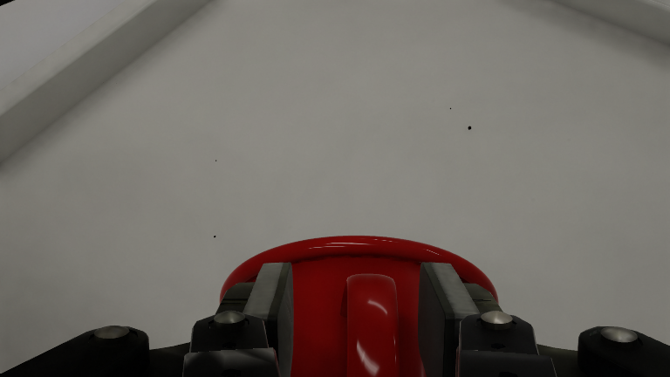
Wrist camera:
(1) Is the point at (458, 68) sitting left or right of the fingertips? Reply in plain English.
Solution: Right, no doubt.
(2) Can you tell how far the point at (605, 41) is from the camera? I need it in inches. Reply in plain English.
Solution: 16.3 inches or so.
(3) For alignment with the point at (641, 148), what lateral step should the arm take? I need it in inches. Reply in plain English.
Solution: 5.9 inches to the right, more or less.
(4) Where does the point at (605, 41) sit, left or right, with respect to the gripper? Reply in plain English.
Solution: Looks like right.
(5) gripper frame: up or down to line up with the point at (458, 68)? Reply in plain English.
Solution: Move up.
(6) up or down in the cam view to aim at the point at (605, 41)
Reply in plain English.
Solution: Should be up.
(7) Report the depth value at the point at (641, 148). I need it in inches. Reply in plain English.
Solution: 14.3 inches or so.
